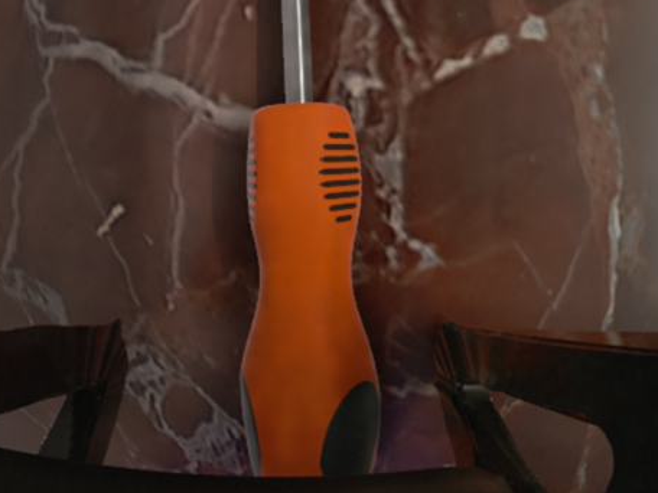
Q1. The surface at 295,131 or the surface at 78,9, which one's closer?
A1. Comparing how far the surface at 78,9 and the surface at 295,131 are from the camera, the nearer is the surface at 295,131.

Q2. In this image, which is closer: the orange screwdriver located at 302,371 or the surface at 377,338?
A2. Looking at the orange screwdriver located at 302,371 and the surface at 377,338, what sits nearer the lens is the orange screwdriver located at 302,371.

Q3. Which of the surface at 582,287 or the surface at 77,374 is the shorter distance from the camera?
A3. When the surface at 582,287 and the surface at 77,374 are compared by distance to the camera, the closer is the surface at 77,374.

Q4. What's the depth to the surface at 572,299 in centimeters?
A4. Measured from the camera, the surface at 572,299 is 9.7 cm away.

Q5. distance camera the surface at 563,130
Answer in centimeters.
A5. From the lens, the surface at 563,130 is about 8.9 cm away.

